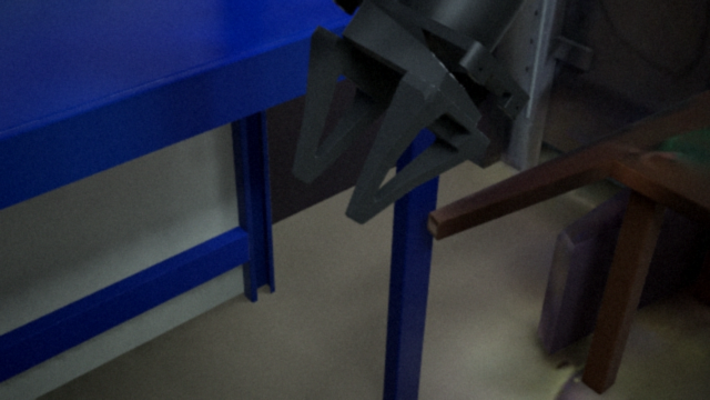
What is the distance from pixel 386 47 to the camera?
1.334 feet

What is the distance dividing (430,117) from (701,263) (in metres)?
1.289

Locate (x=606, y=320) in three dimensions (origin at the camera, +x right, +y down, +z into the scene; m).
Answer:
(0.380, 0.182, 1.270)

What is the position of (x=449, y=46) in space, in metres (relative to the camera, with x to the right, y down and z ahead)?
(0.045, -0.073, 0.397)

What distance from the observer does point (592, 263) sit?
1312 millimetres

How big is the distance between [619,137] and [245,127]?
55.2cm

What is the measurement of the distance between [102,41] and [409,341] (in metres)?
0.616

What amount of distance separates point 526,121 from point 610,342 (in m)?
0.636

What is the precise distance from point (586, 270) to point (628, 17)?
0.504m

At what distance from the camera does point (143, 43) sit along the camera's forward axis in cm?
76.3

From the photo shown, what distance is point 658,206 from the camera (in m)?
1.129

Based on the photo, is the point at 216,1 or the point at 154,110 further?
the point at 216,1

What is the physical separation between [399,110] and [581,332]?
111.2 cm

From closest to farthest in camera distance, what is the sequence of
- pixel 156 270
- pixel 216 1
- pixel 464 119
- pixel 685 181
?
1. pixel 464 119
2. pixel 216 1
3. pixel 685 181
4. pixel 156 270

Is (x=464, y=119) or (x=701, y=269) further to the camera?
(x=701, y=269)

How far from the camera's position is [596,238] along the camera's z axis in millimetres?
1286

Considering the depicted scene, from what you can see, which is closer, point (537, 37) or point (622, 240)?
point (622, 240)

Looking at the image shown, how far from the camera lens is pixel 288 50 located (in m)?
0.776

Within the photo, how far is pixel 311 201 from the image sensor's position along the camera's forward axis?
1733mm

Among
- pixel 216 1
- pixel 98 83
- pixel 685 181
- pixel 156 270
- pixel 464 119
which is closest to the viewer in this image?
pixel 464 119

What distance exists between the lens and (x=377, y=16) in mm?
415

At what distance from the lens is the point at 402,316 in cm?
112.9

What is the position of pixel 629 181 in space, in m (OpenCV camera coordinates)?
(0.363, -0.024, 1.111)
